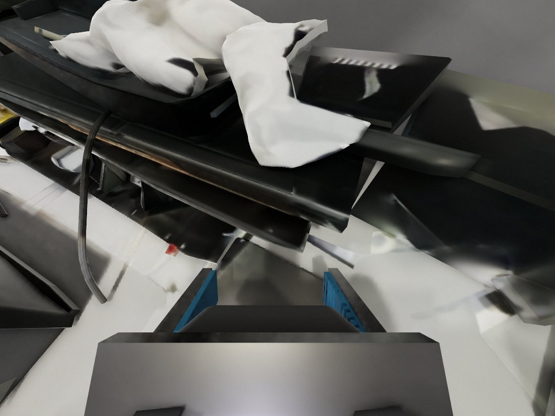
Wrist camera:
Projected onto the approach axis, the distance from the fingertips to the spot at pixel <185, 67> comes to 20 mm.
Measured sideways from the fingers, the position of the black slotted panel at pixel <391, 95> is 80 mm to the right.
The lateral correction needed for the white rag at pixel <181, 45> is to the left.
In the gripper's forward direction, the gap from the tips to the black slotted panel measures 27 mm.
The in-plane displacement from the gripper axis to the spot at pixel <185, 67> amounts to 52 mm to the left and 133 mm up.
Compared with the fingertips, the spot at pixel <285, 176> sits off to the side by 9 mm to the right.
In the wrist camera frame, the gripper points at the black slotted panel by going up.
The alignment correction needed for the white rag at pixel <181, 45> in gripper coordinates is 55 mm to the left and 147 mm up.
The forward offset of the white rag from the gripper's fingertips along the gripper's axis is 25 mm.
